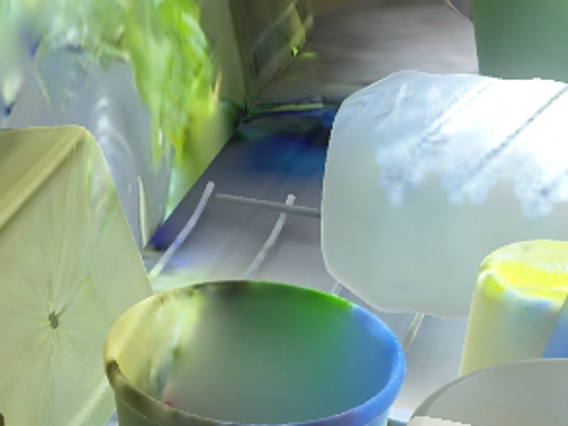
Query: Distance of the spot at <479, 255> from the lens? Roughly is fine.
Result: 61cm
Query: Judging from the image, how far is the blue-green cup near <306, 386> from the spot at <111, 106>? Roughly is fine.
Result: 18cm
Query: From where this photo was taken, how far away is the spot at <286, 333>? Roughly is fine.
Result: 53cm
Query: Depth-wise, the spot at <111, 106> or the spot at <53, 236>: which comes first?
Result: the spot at <53, 236>
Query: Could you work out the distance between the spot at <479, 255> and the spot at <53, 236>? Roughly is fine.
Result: 15cm
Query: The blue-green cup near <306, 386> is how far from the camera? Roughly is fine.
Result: 53cm
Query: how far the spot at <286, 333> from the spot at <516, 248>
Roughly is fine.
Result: 8cm
